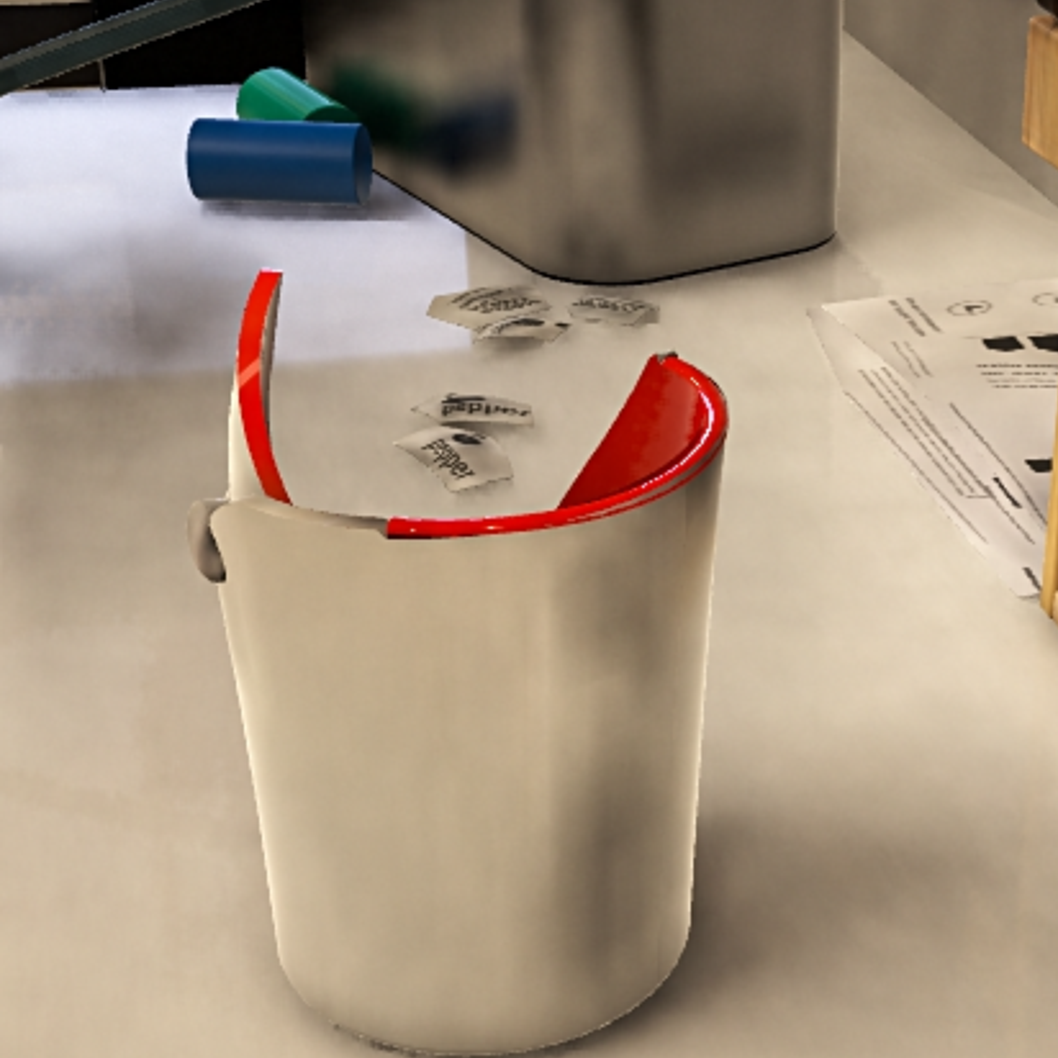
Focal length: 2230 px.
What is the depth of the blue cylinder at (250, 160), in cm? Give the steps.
Actual size: about 6.5 cm
Edges: (185, 158), (372, 165)
Size in pixels = sqrt((372 - 185)^2 + (165 - 158)^2) = 187 px
Distance = focal length * actual size / size in pixels = 2230 * 6.5 / 187 = 77.5 cm
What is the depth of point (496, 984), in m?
0.385
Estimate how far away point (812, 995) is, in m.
0.414
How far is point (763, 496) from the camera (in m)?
0.603
